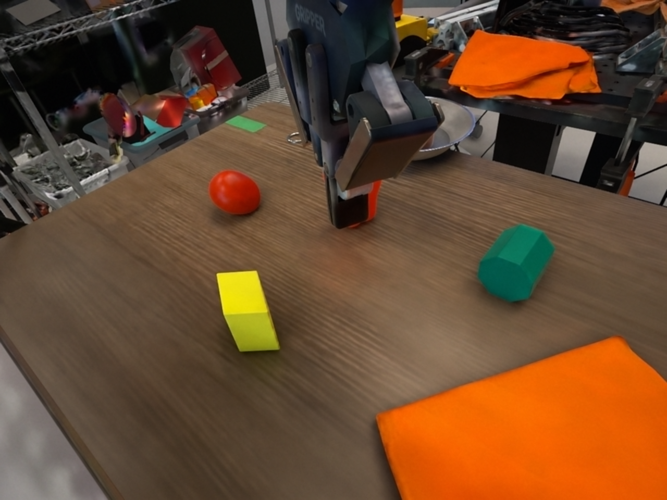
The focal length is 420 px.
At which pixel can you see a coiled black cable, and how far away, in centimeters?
(544, 22), 57.7 centimeters

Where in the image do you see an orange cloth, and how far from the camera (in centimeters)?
(529,67), 52.6 centimeters

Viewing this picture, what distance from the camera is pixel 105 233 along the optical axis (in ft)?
1.34

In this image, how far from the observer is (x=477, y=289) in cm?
30.6

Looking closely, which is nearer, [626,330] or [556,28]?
[626,330]

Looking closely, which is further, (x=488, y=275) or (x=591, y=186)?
(x=591, y=186)

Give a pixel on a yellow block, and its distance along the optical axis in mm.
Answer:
(250, 322), 265 mm

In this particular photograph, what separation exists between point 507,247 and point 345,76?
0.574 feet

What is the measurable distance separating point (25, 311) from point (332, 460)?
279 mm

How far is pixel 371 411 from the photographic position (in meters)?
0.25

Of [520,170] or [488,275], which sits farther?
[520,170]

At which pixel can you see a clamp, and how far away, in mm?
[443,56], 600 mm

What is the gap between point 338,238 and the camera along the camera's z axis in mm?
365

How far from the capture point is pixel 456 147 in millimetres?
882

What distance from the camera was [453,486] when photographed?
0.652 feet

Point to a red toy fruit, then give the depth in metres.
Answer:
(238, 189), 0.385 metres

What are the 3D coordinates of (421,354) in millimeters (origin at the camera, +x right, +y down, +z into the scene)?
(57, 67, 271)

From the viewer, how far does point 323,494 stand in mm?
216

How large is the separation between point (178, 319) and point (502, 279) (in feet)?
0.77

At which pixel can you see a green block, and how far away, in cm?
[518,260], 27.2 cm

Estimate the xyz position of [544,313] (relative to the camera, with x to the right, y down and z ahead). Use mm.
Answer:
(143, 43, 285)

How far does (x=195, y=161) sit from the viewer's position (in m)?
0.50

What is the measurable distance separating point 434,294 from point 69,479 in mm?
247
